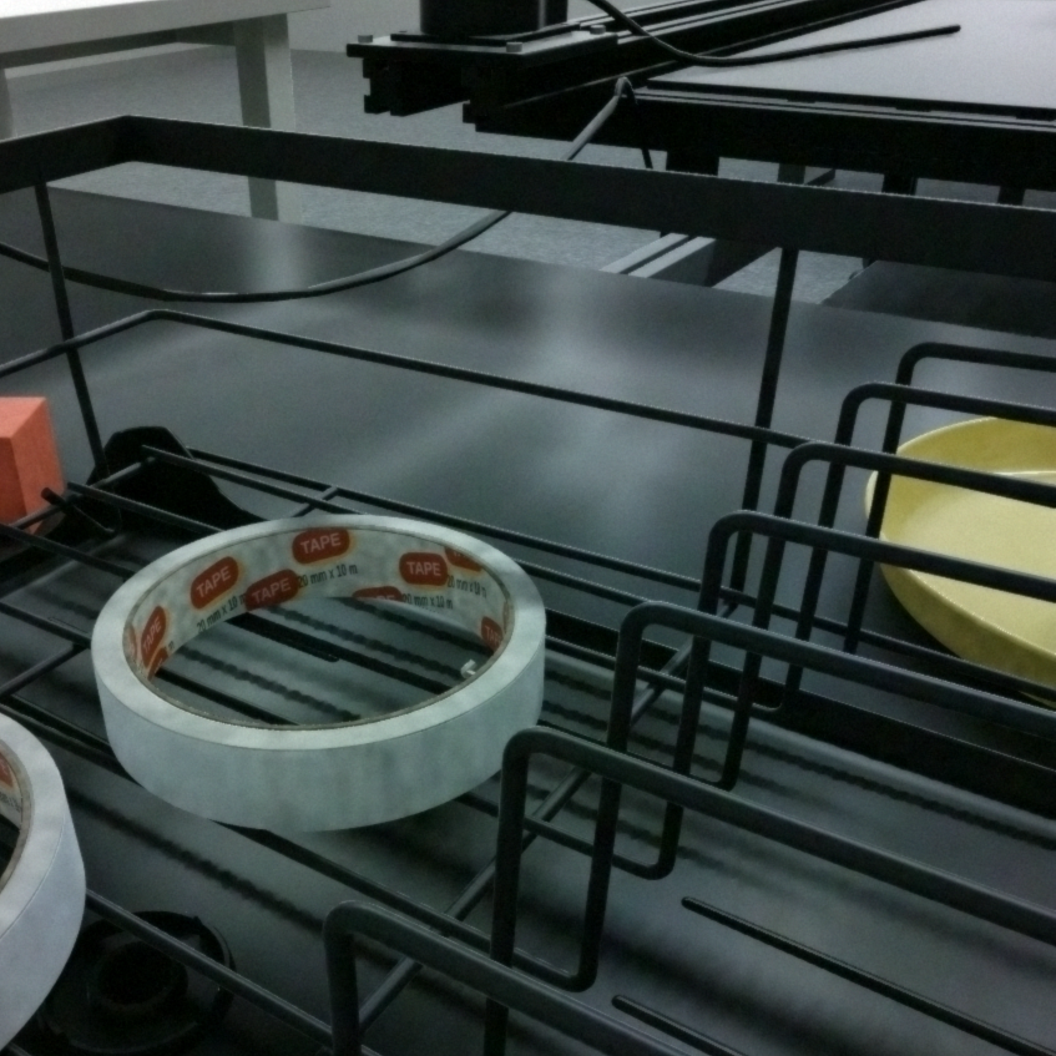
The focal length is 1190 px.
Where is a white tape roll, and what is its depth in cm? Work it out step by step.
Location: (451, 736)
Opposite edges: (95, 673), (543, 673)
Apparent size = 543 - 95 = 448 px
True size ≈ 8.5 cm
Distance = focal length × true size / apparent size = 1190 × 8.5 / 448 = 22.6 cm
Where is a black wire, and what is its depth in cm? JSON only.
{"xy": [676, 54], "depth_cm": 78.8}
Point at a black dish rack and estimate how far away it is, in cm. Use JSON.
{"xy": [324, 1049], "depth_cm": 18.1}
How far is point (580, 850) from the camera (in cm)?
21.1
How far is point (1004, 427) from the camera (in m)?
0.407
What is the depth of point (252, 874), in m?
0.245
